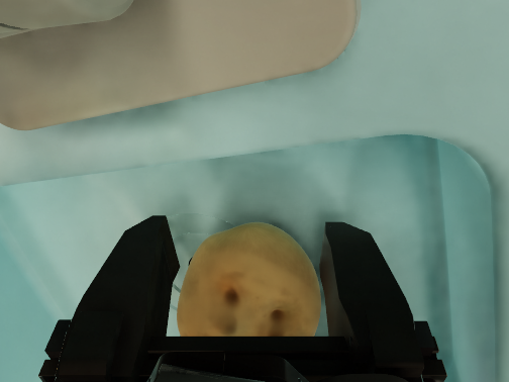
Distance from the claw tips to the surface at (391,262) is estimated at 63 mm.
The sideways correction needed to align the end effector with the surface at (63,317) is 106 mm to the left.
The approach-axis offset between the TCP and the surface at (311,176) is 24 mm.
Projected onto the approach axis, the distance from the fingertips to the surface at (63,317) comes to 29 mm.
To grasp the surface at (311,176), the jaws have to slide right.
